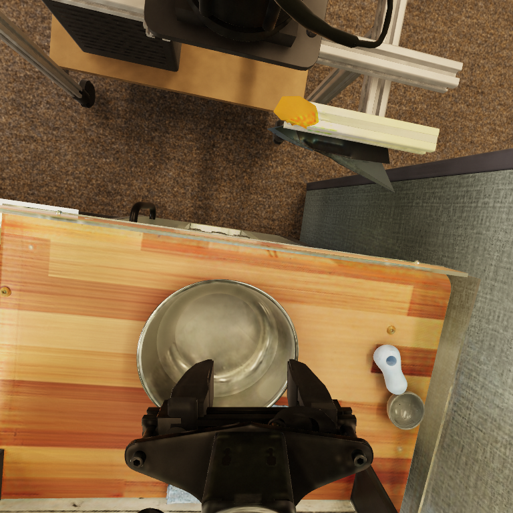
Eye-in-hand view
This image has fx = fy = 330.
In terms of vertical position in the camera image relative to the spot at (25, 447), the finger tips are further up.
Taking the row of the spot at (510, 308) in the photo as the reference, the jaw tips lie below it.
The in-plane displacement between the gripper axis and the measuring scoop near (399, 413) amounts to 142 millimeters right and 90 millimeters down.
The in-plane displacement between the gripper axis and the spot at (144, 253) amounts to 88 millimeters left and 69 millimeters up.
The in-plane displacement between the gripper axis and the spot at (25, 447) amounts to 192 millimeters left and 94 millimeters down.
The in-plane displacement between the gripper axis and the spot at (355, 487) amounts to 100 millimeters right and 167 millimeters down.
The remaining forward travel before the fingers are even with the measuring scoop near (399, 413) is 116 millimeters.
